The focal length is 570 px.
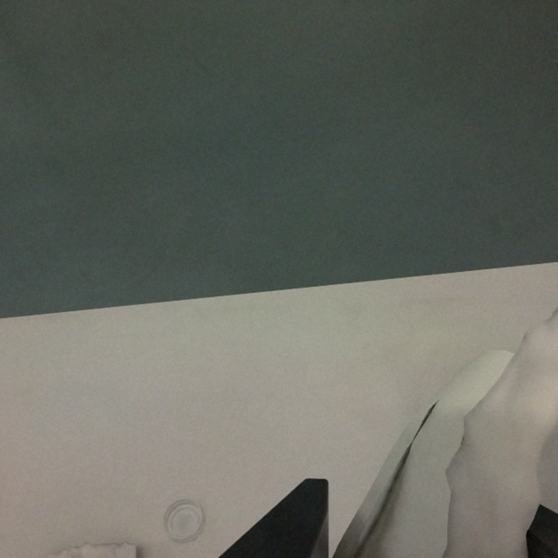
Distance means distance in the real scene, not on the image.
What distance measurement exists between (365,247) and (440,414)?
1.580m

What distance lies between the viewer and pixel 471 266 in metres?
1.555

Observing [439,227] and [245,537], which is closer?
[245,537]

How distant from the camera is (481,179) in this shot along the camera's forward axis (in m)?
1.782

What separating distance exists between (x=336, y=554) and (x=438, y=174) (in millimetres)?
1835

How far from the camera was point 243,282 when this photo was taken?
5.230 feet

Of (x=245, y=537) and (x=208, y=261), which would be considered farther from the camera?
(x=208, y=261)

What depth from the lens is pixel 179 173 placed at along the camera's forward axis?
1.946m

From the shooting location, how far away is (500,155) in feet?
6.061

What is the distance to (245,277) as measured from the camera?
160.6 centimetres

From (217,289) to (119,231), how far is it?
1.387 feet

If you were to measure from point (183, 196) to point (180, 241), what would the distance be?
0.206 m

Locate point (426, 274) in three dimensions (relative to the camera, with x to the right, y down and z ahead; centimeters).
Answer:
(40.1, -1.3, 155.2)

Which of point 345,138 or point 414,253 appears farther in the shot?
point 345,138

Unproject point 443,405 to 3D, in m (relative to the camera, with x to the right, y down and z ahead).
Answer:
(0.023, 0.018, 0.080)

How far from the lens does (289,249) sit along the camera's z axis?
1.661 m

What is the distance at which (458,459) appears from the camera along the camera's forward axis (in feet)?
0.237

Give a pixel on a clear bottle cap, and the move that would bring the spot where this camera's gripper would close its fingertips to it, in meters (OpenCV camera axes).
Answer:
(181, 520), offset (-0.094, 0.145, 0.339)
